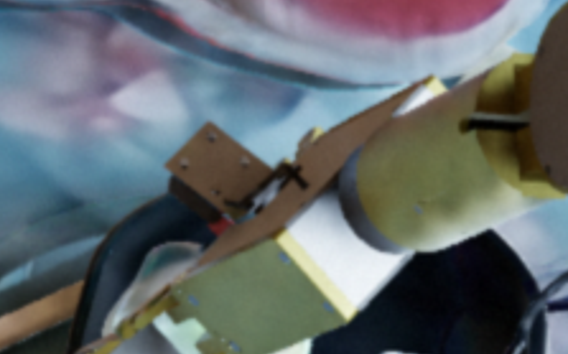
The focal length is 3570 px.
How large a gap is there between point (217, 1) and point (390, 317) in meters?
0.21

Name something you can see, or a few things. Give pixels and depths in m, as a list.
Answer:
- dark cable [536, 306]: 1.472 m

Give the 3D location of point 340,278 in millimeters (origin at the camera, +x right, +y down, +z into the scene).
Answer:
(19, 35, 1238)

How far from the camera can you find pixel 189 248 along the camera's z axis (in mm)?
1442

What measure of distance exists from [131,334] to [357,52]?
1.031ft

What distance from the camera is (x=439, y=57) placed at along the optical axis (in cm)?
160.6

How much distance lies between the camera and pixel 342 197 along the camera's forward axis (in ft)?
4.08

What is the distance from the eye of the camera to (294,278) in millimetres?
1241

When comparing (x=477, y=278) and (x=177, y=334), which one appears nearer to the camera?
(x=177, y=334)

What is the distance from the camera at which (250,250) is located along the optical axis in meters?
1.25

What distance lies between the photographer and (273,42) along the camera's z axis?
1.63 m

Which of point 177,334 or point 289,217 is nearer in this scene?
point 289,217

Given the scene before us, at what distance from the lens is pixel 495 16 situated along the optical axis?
1.61 metres

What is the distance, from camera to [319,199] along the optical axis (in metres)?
1.24

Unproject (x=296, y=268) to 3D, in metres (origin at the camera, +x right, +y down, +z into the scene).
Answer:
(0.004, 0.032, 1.234)

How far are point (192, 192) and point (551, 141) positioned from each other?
8.90 inches

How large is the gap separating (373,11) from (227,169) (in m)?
0.28
